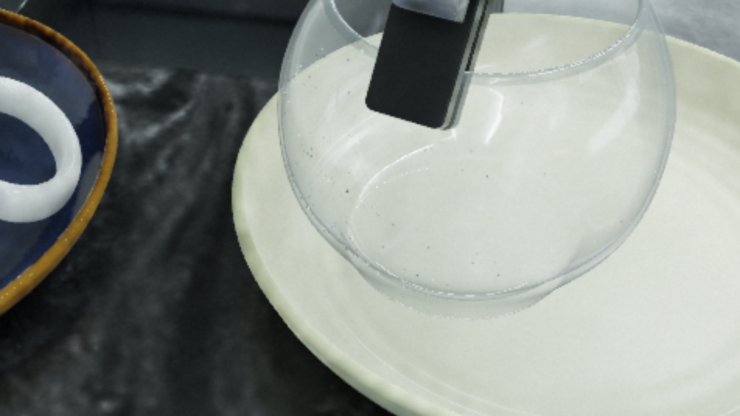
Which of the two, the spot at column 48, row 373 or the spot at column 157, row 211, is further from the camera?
the spot at column 157, row 211
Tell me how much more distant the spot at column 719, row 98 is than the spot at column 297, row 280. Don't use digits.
seventy-six millimetres
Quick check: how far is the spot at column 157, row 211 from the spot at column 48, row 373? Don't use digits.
eighty-five millimetres
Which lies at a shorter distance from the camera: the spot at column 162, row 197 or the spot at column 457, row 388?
the spot at column 457, row 388
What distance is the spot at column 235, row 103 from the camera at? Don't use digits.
four hundred thirty-two millimetres
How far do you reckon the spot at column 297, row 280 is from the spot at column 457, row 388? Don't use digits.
sixty-six millimetres
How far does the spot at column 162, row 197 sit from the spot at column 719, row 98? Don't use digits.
two hundred twenty-six millimetres
